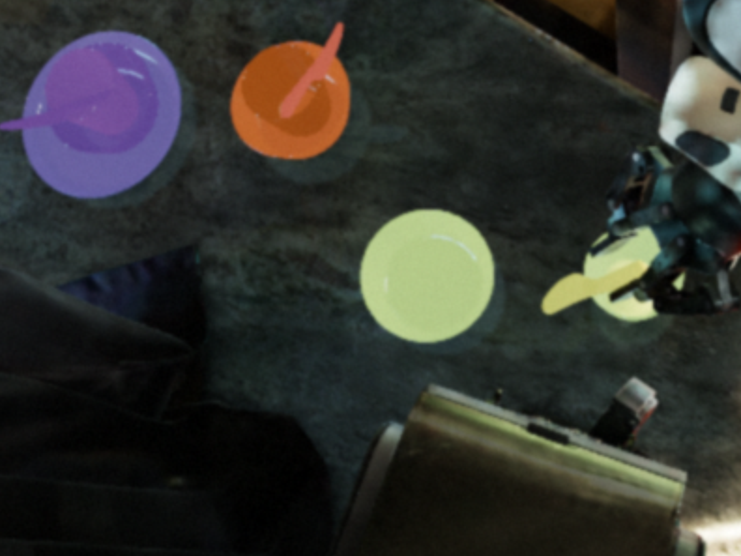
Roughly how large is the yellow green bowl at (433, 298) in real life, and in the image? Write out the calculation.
Real size ≈ 12.0 cm
Opposite edges: (427, 209), (427, 342)
Size in the image = 342 - 209 = 133 px
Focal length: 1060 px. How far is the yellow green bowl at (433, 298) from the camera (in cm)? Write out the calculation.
Depth = focal length · real size / size in the image = 1060 · 12.0 / 133 = 95.6 cm
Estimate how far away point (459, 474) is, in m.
0.603
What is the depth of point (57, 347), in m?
0.886
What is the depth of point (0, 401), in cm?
79.1
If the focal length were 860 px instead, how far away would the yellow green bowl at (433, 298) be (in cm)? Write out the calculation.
Depth = focal length · real size / size in the image = 860 · 12.0 / 133 = 77.6 cm
